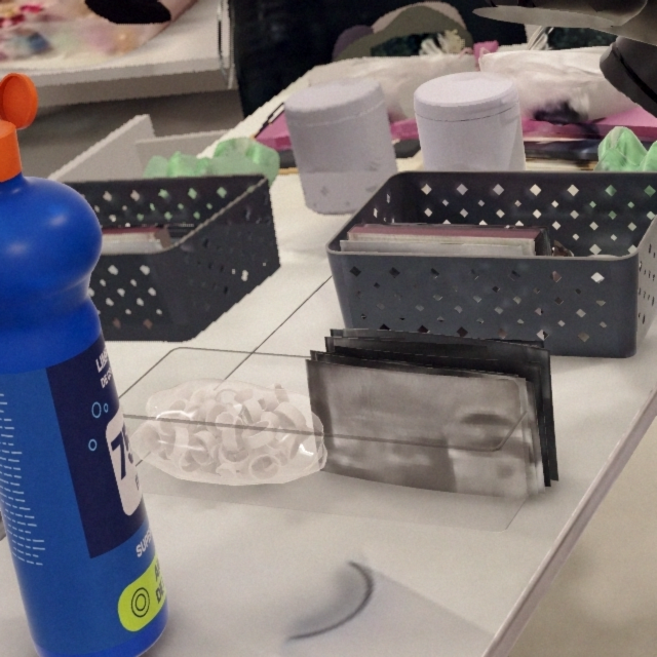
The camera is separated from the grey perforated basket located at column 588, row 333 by 1161 millimetres.
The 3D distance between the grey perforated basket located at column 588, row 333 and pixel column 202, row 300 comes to 233 millimetres.
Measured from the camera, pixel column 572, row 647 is 1134 millimetres away.
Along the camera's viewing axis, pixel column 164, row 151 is 1141 millimetres out.
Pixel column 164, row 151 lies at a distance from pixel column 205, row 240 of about 70 millimetres.
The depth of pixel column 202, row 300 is 1183 millimetres.
